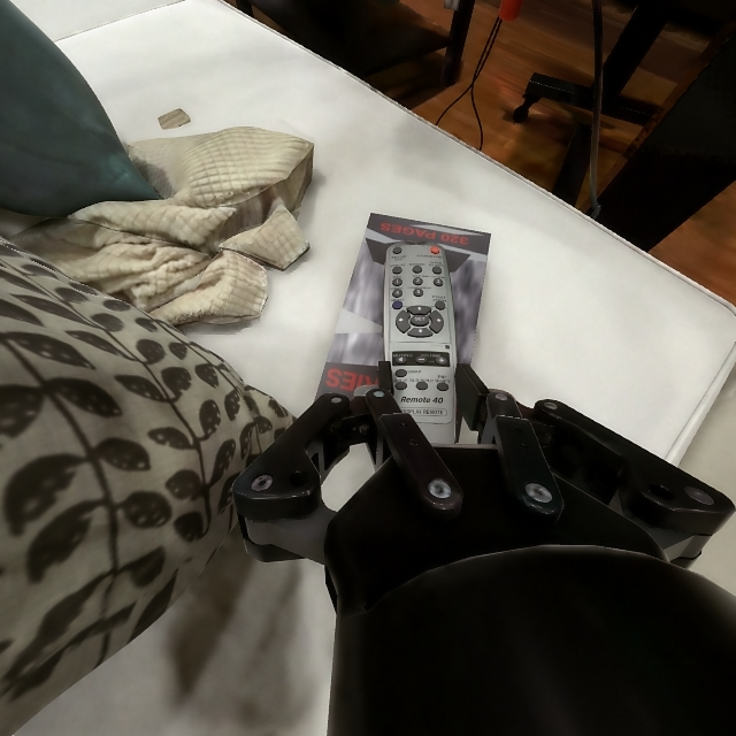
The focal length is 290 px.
How far does the camera sit from the surface at (48, 346)? Reply in plain English.
=> Its depth is about 0.093 m.
How far is the surface at (351, 85) to the surface at (55, 227)? Reply in plain English.
=> 0.365 m or so.
How far away from the viewer does the surface at (55, 227) sit? Reply in plain English.
=> 0.233 m from the camera.
Check whether the distance from the camera to the surface at (303, 199) is below 0.6 m.
=> Yes
Estimate how far from the lens the surface at (320, 615) is. Reply in plain English.
=> 0.180 m or so.
What depth does the camera see the surface at (142, 107) at? Reply in plain English.
=> Approximately 0.331 m.
Is the surface at (336, 117) less than 0.2 m away from where the picture was taken?
=> No
